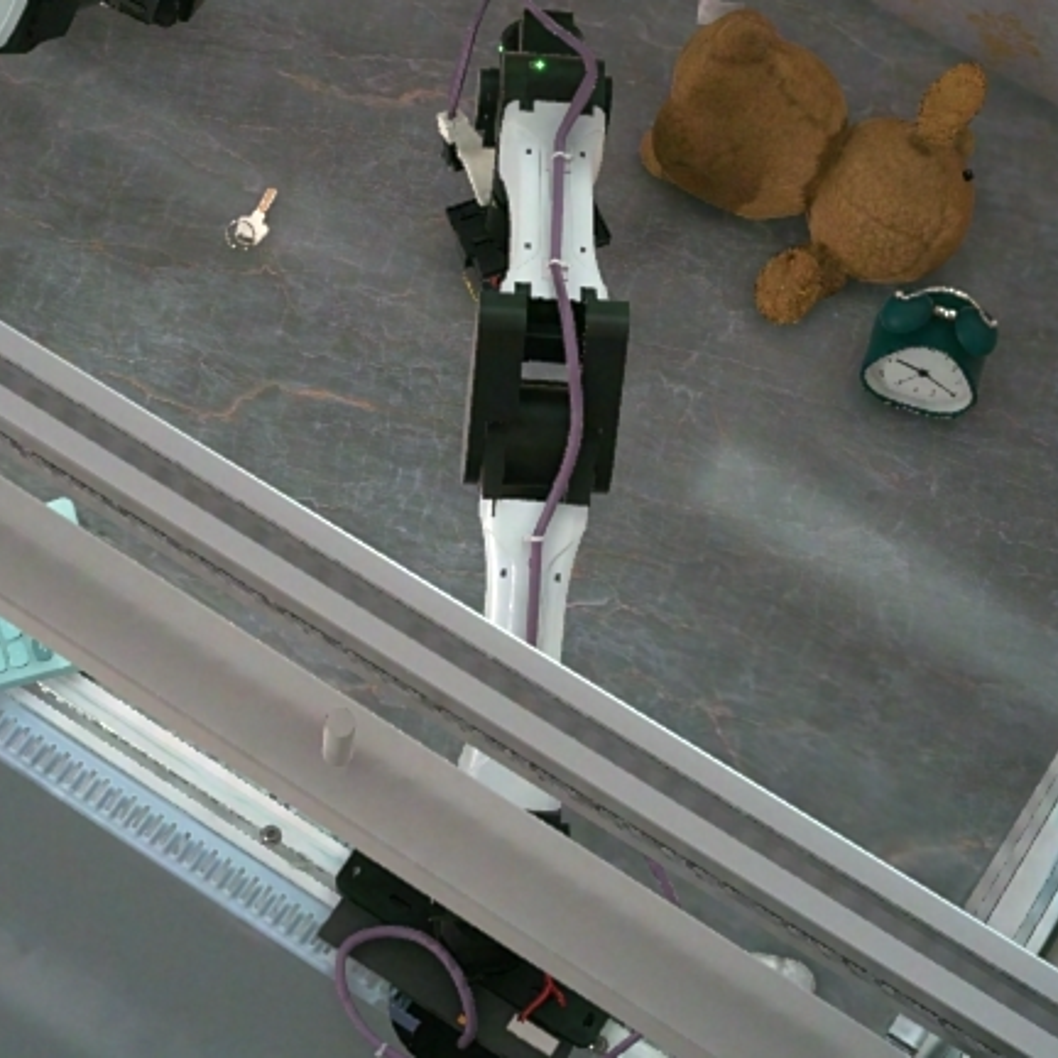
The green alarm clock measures 0.08 meters across.
